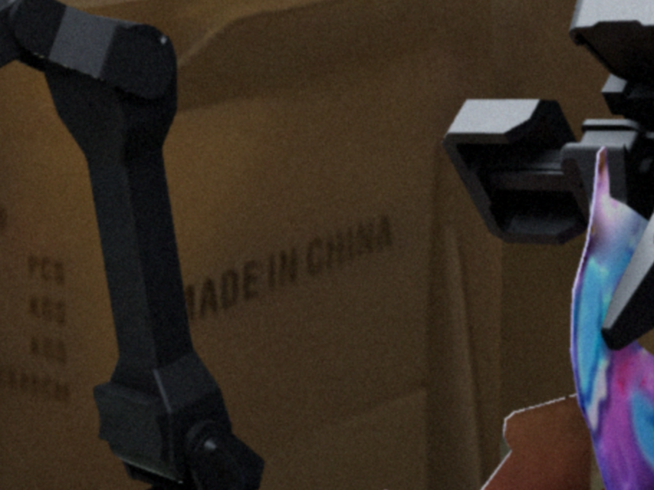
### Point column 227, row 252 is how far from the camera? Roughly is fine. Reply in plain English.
Point column 227, row 252 sits 9 ft from the camera.

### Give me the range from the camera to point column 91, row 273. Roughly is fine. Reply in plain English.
From the lens, point column 91, row 273 is about 8 ft away.

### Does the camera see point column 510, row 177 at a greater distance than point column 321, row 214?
No

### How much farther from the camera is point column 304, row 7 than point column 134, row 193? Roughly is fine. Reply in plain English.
Point column 304, row 7 is more remote from the camera than point column 134, row 193 by 4 ft.

